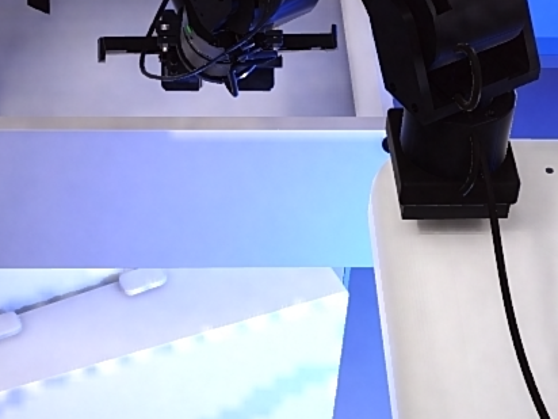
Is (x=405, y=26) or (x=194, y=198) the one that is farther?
(x=194, y=198)

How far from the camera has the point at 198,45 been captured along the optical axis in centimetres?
124.2

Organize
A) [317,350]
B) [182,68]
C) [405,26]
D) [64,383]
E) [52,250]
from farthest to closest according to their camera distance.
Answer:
1. [317,350]
2. [64,383]
3. [52,250]
4. [182,68]
5. [405,26]

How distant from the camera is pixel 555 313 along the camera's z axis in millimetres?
1035

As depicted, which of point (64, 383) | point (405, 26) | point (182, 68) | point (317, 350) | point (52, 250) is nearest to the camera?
point (405, 26)

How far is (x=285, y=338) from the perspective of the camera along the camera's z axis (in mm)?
1617

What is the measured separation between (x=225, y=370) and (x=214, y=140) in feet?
1.068

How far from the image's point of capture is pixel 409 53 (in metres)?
0.983

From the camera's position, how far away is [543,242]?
1074 mm

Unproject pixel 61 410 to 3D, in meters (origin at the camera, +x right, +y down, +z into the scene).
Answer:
(-0.183, 0.169, 1.556)

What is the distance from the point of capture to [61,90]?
5.130 feet

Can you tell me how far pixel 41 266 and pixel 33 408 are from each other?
16.1 centimetres

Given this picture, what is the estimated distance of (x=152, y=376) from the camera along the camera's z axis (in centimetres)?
157.6

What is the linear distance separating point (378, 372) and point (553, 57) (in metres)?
0.549

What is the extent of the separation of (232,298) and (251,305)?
18 mm

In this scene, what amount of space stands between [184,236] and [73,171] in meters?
0.109

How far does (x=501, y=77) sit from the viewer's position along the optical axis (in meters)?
1.013

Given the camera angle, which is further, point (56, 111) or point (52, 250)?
point (56, 111)

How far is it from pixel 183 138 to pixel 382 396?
0.677 m

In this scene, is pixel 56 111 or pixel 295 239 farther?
pixel 56 111

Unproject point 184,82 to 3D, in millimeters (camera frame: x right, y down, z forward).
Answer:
(-69, -93, 1350)

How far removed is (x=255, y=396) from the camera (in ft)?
5.446

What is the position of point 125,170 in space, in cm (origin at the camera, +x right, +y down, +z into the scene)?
(-11.4, -2.9, 136.7)
